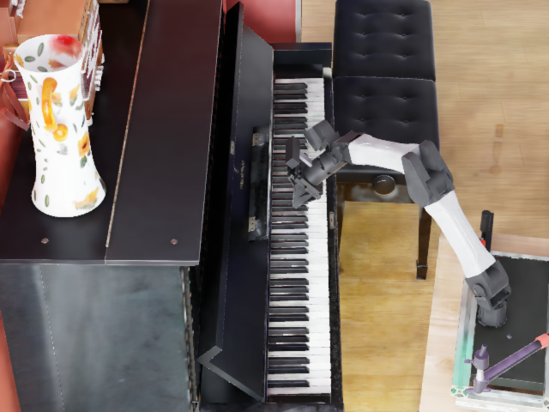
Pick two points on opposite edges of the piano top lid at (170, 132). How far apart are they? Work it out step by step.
True size ≈ 17.6 cm
Edges: (128, 129), (210, 136)
Size in the image = √((210 - 128)² + (136 - 129)²) = 82 px
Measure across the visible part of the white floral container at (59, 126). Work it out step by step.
True size ≈ 35.5 cm
Edges: (47, 34), (72, 216)
Size in the image = √((72 - 47)² + (216 - 34)²) = 184 px
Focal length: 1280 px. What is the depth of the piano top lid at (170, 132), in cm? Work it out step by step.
Depth = focal length · true size / size in the image = 1280 · 17.6 / 82 = 274.7 cm
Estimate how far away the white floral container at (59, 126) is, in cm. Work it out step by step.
Depth = focal length · true size / size in the image = 1280 · 35.5 / 184 = 247.0 cm
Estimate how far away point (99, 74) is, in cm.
278.8
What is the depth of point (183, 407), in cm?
268.6
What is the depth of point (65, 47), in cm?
238.3
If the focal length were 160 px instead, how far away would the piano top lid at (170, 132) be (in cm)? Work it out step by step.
Depth = focal length · true size / size in the image = 160 · 17.6 / 82 = 34.3 cm
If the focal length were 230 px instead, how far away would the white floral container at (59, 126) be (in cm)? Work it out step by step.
Depth = focal length · true size / size in the image = 230 · 35.5 / 184 = 44.4 cm
